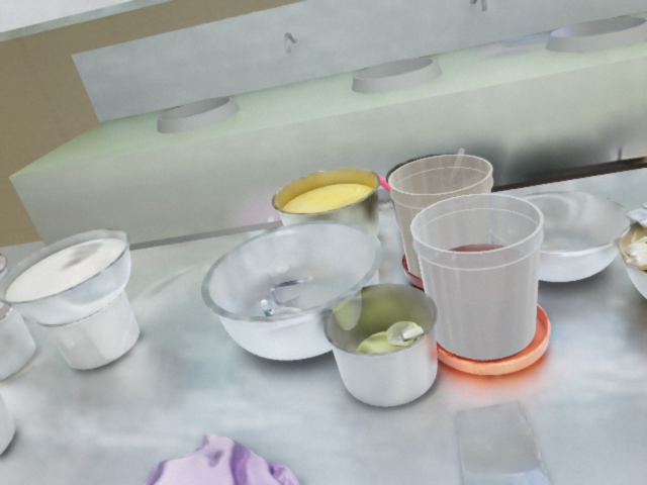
Which has the lower depth value, the white tub @ [115, 340] or the small steel pot @ [378, 377]? Answer: The small steel pot.
I want to know how far the white tub @ [115, 340] is from the small steel pot @ [378, 377]. No need to be exact. Answer: About 0.4 m.
the depth at the bowl @ [87, 285]? No need to be exact. Answer: About 0.7 m.
Is the distance from the camera to pixel [608, 67] smaller than the distance from the camera to the orange lid @ [484, 368]? Answer yes or no. Answer: No.
